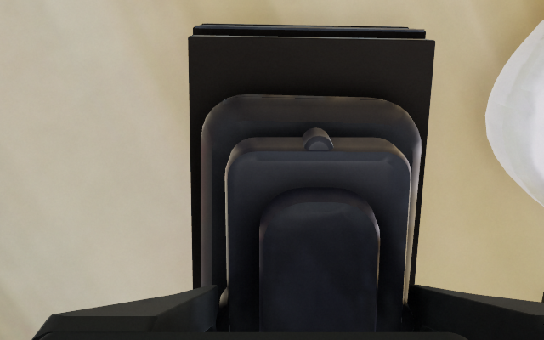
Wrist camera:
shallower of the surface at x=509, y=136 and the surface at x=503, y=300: surface at x=503, y=300
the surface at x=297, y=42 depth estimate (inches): 8.1
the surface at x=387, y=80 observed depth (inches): 8.2
